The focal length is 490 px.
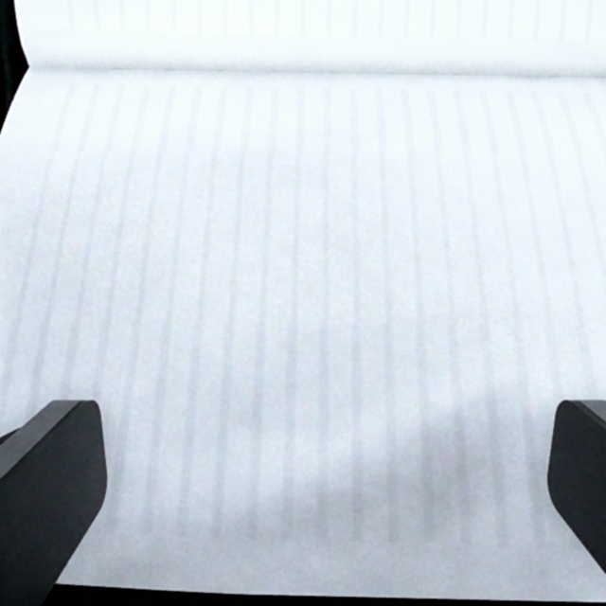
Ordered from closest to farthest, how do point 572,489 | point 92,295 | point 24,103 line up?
1. point 572,489
2. point 92,295
3. point 24,103

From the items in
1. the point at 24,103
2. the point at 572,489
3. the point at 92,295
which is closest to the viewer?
the point at 572,489

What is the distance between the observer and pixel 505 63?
0.156 m

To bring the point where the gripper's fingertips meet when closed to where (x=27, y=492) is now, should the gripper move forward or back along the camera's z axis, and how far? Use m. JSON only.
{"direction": "back", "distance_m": 0.032}

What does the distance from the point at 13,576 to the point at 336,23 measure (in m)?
0.158

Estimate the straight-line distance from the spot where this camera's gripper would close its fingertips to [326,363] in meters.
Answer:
0.025

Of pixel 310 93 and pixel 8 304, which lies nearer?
pixel 8 304

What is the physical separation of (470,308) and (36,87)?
0.480 ft

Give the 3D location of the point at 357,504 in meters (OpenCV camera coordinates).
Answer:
(0.012, 0.046, 0.112)

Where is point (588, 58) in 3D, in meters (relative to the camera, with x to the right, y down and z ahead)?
(0.089, -0.077, 0.155)

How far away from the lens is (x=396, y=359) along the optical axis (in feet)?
0.400

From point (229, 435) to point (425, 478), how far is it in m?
0.047

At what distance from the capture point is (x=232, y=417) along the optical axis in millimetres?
119

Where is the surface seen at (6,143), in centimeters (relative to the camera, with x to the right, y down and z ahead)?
(-8.7, -4.7, 14.5)

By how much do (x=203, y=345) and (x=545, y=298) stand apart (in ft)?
0.288

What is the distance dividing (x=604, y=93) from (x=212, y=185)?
124 millimetres

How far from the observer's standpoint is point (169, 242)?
0.437 feet

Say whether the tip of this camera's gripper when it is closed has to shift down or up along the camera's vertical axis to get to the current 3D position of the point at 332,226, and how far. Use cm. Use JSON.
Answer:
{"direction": "up", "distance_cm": 4.6}

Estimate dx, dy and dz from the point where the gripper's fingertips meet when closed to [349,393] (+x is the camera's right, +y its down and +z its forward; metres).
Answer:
(0.007, -0.004, 0.020)

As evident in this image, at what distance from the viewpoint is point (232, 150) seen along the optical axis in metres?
0.143

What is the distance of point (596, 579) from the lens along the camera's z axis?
106 millimetres

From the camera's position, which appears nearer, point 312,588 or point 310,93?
point 312,588

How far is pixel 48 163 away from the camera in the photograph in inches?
5.60

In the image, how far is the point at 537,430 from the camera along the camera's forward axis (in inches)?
4.56

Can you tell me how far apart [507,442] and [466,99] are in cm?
10.1

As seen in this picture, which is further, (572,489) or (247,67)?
(247,67)

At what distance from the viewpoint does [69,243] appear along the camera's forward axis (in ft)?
0.438
